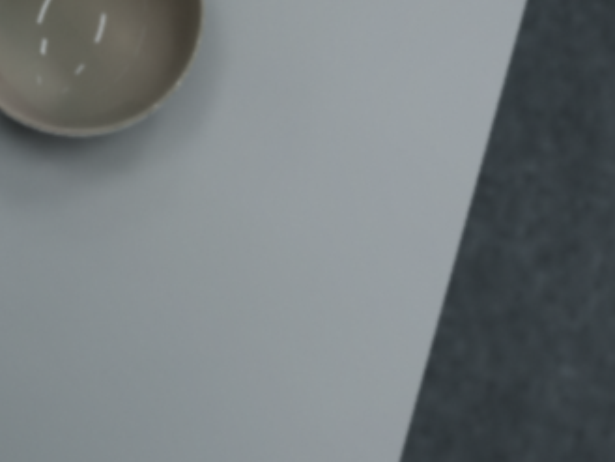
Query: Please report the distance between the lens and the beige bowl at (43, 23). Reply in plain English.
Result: It's 96.8 cm away.
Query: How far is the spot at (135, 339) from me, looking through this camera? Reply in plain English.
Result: About 96.3 cm from the camera.
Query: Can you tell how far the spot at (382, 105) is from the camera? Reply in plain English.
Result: Approximately 99.9 cm.
